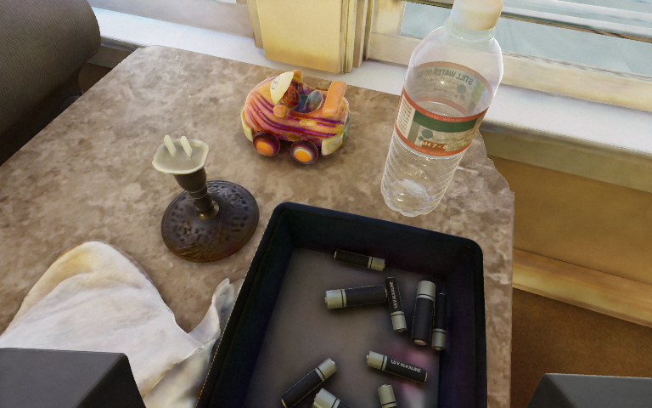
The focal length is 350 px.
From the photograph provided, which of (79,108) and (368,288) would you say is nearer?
(368,288)

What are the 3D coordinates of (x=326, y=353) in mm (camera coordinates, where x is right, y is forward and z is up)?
(0, 269, -115)

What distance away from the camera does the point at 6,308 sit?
11.42 inches

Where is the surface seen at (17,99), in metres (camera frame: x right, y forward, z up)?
(-0.348, 0.394, 0.118)

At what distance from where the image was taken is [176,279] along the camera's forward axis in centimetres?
30.8

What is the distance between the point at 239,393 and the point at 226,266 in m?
0.11

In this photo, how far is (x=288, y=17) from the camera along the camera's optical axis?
0.51 meters

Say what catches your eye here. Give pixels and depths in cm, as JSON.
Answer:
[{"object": "battery", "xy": [340, 295], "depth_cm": 28.0}, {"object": "clear plastic bottle", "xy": [434, 140], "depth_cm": 25.7}, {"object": "orange toy vehicle", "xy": [311, 119], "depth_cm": 36.1}, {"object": "dark candlestick", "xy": [226, 217], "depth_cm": 32.9}]

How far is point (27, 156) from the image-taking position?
385 millimetres

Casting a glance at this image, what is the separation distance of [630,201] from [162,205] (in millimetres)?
738

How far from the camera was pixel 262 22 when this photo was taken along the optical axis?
0.53 metres

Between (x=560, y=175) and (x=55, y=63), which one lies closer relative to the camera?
(x=55, y=63)

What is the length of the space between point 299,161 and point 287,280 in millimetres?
138

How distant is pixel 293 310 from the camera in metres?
0.29

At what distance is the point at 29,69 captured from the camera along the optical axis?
0.40m

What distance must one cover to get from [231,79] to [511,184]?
0.53 meters

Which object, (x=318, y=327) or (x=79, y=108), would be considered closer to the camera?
(x=318, y=327)

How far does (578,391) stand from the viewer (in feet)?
0.15
